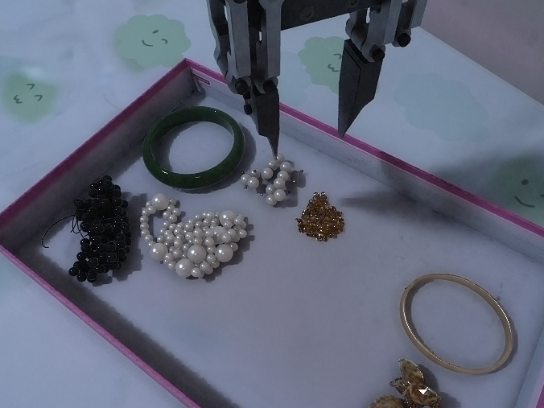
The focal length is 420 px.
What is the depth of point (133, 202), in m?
0.30
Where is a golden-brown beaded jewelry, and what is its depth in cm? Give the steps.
Position in the image: (309, 234)
Opposite edges: (306, 208), (339, 231)
Apparent span = √((339 - 306)² + (231 - 208)²) = 40 px
True span ≈ 2.8 cm
Distance from the camera = focal length · true span / apparent span = 420 · 2.8 / 40 = 29.4 cm
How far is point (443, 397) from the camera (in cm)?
22.7
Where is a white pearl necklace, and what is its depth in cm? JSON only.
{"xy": [186, 258], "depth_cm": 26.3}
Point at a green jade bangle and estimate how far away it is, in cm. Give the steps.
Position in the image: (229, 165)
Opposite edges: (142, 148), (244, 148)
Apparent span = 244 - 142 = 102 px
True span ≈ 7.4 cm
Distance from the camera = focal length · true span / apparent span = 420 · 7.4 / 102 = 30.5 cm
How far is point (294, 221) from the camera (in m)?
0.28
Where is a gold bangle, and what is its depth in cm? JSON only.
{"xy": [495, 307], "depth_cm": 24.9}
